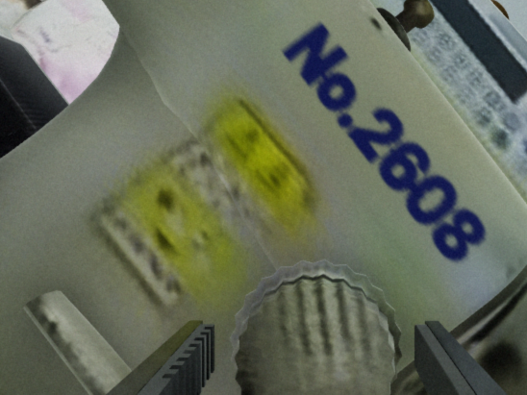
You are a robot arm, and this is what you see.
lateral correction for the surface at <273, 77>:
left
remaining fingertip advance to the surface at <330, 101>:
0.024 m
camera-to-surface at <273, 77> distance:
0.142 m
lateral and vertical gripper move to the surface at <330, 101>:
right 0.005 m, then up 0.069 m
